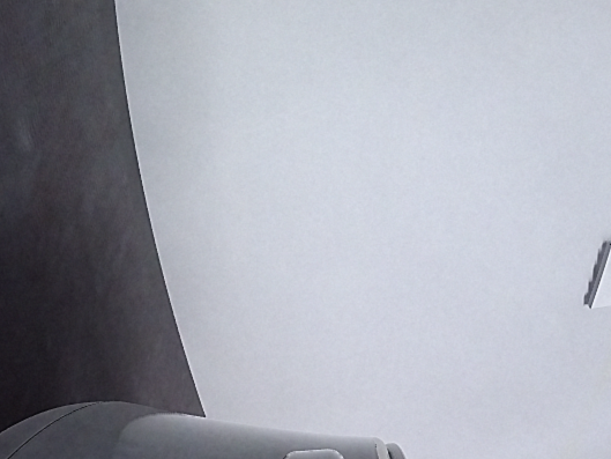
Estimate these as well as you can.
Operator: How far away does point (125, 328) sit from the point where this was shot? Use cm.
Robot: Around 37.2 centimetres
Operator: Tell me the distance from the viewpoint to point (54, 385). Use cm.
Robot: Around 26.1 centimetres
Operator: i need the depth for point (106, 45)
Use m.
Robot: Around 0.324 metres
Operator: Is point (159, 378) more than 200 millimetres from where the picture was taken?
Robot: Yes
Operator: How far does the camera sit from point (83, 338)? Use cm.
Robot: Around 30.2 centimetres
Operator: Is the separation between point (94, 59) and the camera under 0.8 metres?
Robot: Yes
